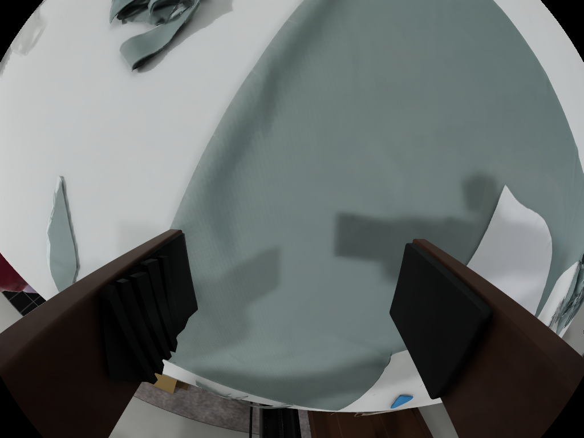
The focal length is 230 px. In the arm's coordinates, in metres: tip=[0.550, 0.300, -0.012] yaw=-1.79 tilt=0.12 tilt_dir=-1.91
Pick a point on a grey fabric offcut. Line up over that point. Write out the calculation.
Grey fabric offcut: pixel (56, 248)
Spot straight below the gripper: (284, 217)
Gap right in the image ~ -0.196 m
Gap up in the image ~ -0.027 m
Image right, in the arm's axes = (cos(yaw), sin(yaw)) = (cos(-1.79), sin(-1.79)) = (-0.217, -0.976)
Image up, in the arm's axes = (-sin(yaw), cos(yaw)) = (0.976, -0.217)
Move = gap right * image right + gap up * image up = -0.196 * (-0.217, -0.976) + (-0.027) * (0.976, -0.217) = (0.016, 0.197) m
Target = tip + move = (0.550, 0.300) + (0.016, 0.197) = (0.566, 0.497) m
Length of the move = sqrt(0.016**2 + 0.197**2) = 0.198 m
Lined up before the move (within 0.02 m)? 0.198 >= 0.02, so no
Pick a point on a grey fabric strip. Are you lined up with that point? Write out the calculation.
Grey fabric strip: pixel (137, 53)
Spot straight below the gripper: (284, 217)
Gap right in the image ~ -0.090 m
Gap up in the image ~ 0.102 m
Image right, in the arm's axes = (cos(yaw), sin(yaw)) = (cos(-1.79), sin(-1.79)) = (-0.217, -0.976)
Image up, in the arm's axes = (-sin(yaw), cos(yaw)) = (0.976, -0.217)
Move = gap right * image right + gap up * image up = -0.090 * (-0.217, -0.976) + 0.102 * (0.976, -0.217) = (0.119, 0.066) m
Target = tip + move = (0.550, 0.300) + (0.119, 0.066) = (0.669, 0.366) m
Length of the move = sqrt(0.119**2 + 0.066**2) = 0.136 m
Lined up (within 0.02 m)? 0.136 >= 0.02, so no
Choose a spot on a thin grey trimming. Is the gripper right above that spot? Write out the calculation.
Thin grey trimming: pixel (211, 389)
Spot straight below the gripper: (284, 217)
Gap right in the image ~ -0.068 m
Gap up in the image ~ -0.173 m
Image right, in the arm's axes = (cos(yaw), sin(yaw)) = (cos(-1.79), sin(-1.79)) = (-0.217, -0.976)
Image up, in the arm's axes = (-sin(yaw), cos(yaw)) = (0.976, -0.217)
Move = gap right * image right + gap up * image up = -0.068 * (-0.217, -0.976) + (-0.173) * (0.976, -0.217) = (-0.154, 0.104) m
Target = tip + move = (0.550, 0.300) + (-0.154, 0.104) = (0.396, 0.404) m
Length of the move = sqrt((-0.154)**2 + 0.104**2) = 0.186 m
Lined up (within 0.02 m)? 0.186 >= 0.02, so no
